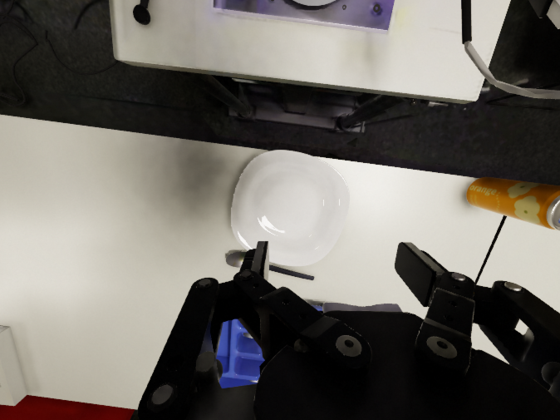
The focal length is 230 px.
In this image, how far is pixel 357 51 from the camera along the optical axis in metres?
0.366

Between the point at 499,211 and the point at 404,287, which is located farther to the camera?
the point at 404,287

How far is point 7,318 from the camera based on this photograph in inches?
21.60

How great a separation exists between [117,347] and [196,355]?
2.289ft

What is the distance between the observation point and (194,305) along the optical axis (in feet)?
0.290

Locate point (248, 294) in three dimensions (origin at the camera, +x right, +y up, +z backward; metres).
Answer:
(-0.013, -0.037, -0.094)

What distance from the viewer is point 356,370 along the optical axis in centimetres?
5.6

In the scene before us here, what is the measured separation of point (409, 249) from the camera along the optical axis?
134mm

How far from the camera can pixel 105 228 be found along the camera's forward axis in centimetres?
47.9

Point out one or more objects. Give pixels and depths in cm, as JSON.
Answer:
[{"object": "white plate", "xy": [277, 187], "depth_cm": 43.8}, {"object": "orange drink can", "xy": [558, 213], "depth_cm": 29.4}]

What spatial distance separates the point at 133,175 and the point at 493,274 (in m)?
0.768

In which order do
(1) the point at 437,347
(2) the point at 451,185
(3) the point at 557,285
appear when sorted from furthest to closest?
(3) the point at 557,285
(2) the point at 451,185
(1) the point at 437,347

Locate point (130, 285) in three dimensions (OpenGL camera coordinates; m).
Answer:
(-0.345, -0.177, -0.511)

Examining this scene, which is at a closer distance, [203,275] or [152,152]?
[152,152]

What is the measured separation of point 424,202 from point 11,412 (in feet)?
4.537

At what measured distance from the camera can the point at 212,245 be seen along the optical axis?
0.479 meters

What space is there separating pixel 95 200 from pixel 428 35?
665 millimetres

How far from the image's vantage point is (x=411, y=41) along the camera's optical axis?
1.181 ft
